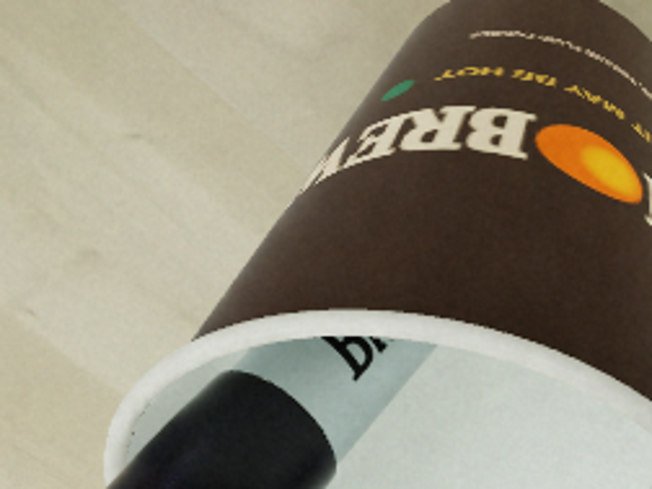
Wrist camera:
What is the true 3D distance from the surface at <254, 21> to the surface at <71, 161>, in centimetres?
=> Roughly 7.0 cm
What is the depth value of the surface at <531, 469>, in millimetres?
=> Roughly 202 mm
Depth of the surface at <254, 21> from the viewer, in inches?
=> Roughly 10.5 in
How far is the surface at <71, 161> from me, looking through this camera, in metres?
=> Roughly 0.305 m
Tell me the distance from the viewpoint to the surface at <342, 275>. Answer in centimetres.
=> Roughly 13.6 cm
